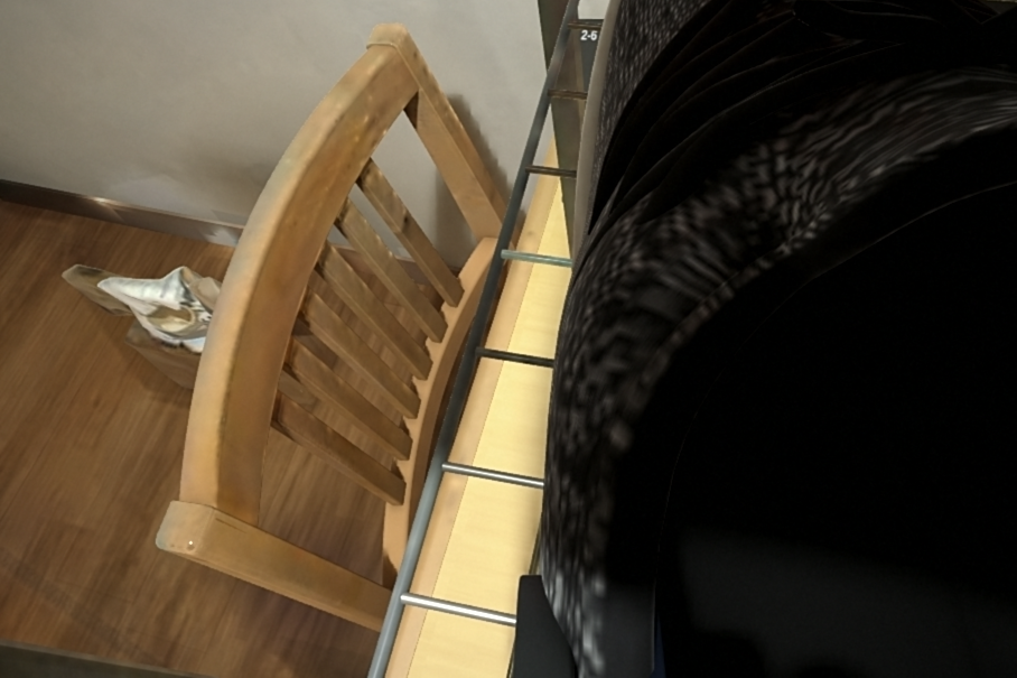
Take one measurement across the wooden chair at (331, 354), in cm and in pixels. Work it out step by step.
Real span ≈ 46.7 cm
Endpoints: (262, 587), (421, 55)
Span in the image = sqrt((421 - 262)^2 + (587 - 55)^2) = 555 px
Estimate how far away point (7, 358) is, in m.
1.583
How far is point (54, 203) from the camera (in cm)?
172.5
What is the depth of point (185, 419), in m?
1.488
